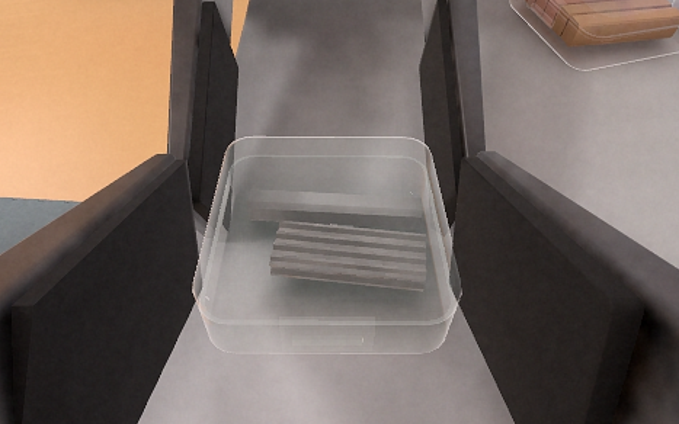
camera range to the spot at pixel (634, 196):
0.139 meters
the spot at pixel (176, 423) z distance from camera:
0.098 meters
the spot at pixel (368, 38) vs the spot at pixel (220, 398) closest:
the spot at pixel (220, 398)
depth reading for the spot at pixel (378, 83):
0.168 meters
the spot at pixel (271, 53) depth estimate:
0.177 meters
